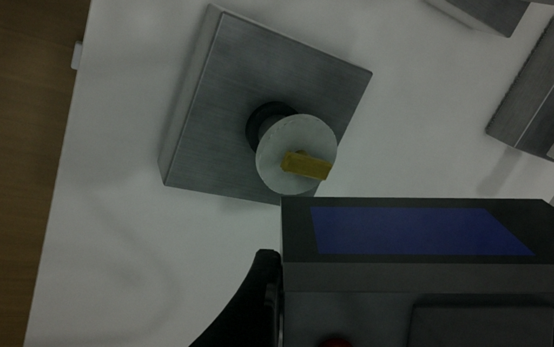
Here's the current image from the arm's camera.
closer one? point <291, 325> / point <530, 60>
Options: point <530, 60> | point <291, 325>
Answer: point <291, 325>
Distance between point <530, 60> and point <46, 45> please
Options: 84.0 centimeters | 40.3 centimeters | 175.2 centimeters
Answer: 84.0 centimeters
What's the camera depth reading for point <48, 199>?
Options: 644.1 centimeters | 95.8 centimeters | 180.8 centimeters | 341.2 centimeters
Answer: 95.8 centimeters
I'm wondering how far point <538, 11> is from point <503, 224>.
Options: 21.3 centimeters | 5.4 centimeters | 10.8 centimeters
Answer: 21.3 centimeters
